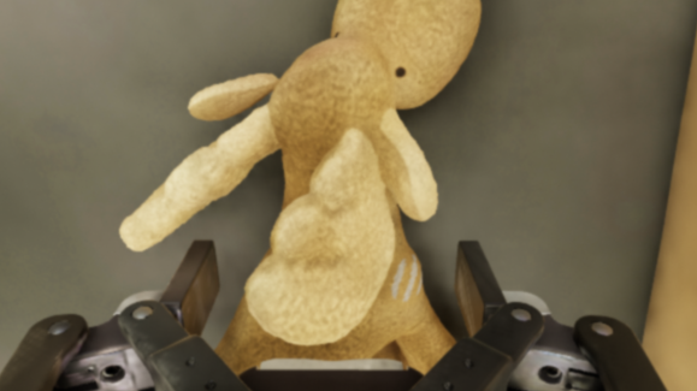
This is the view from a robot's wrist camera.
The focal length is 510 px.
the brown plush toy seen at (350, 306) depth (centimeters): 14.7
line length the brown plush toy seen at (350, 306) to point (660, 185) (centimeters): 14.8
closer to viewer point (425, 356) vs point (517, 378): point (517, 378)
